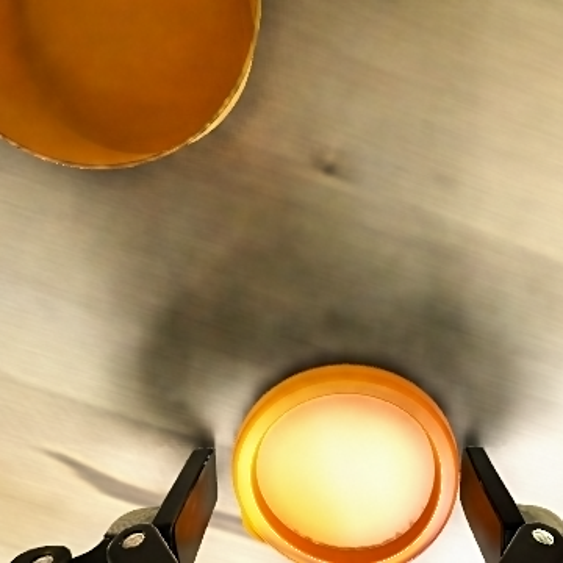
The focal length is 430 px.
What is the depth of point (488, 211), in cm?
13.5
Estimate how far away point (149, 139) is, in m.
0.129
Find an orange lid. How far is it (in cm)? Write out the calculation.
Location: (341, 493)
Edge pixels: (231, 463), (458, 463)
Apparent size = 458 - 231 = 227 px
Real size ≈ 7.6 cm
Distance = focal length · real size / apparent size = 430 · 7.6 / 227 = 14.4 cm
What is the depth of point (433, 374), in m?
0.146
